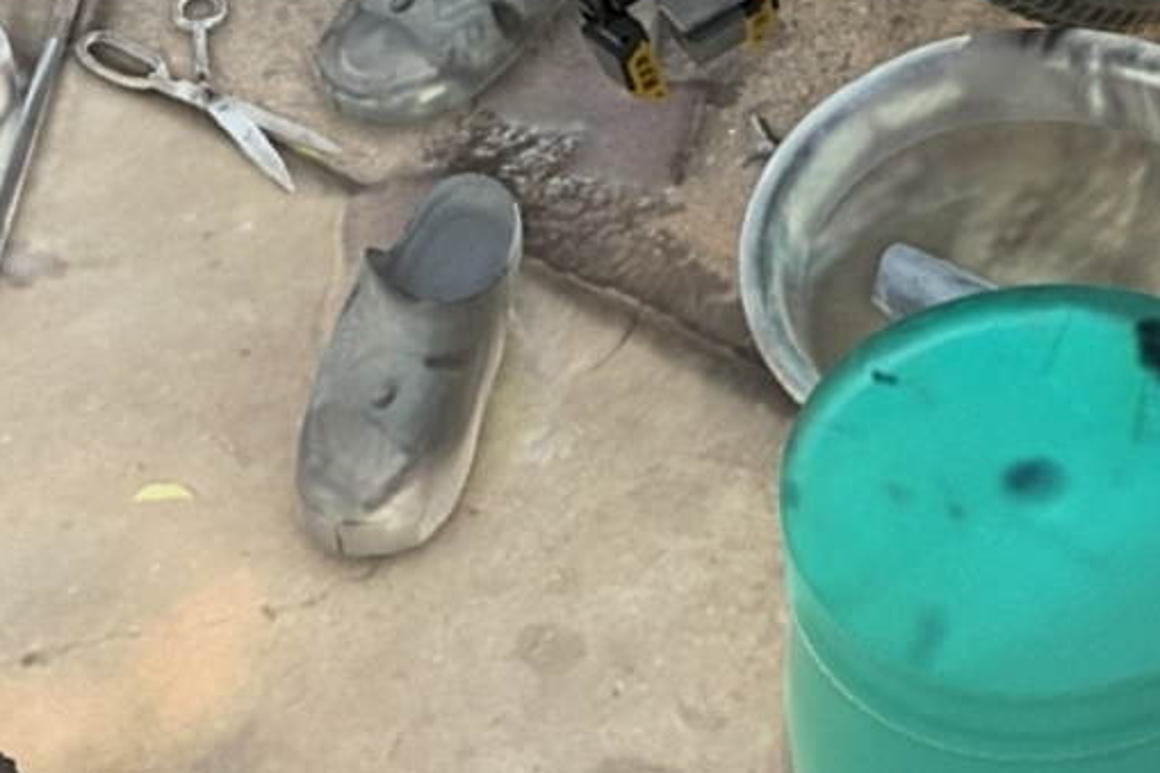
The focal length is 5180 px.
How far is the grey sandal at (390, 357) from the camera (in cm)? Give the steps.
Actual span ≈ 11.3 cm
Edges: (328, 340), (489, 385)
Apparent span = √((489 − 328)² + (385 − 340)²) = 167 px
Distance = focal length × actual span ÷ apparent span = 5180 × 11.3 ÷ 167 = 350.5 cm
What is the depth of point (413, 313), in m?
3.314
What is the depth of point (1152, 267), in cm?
343.1
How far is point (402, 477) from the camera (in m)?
3.286
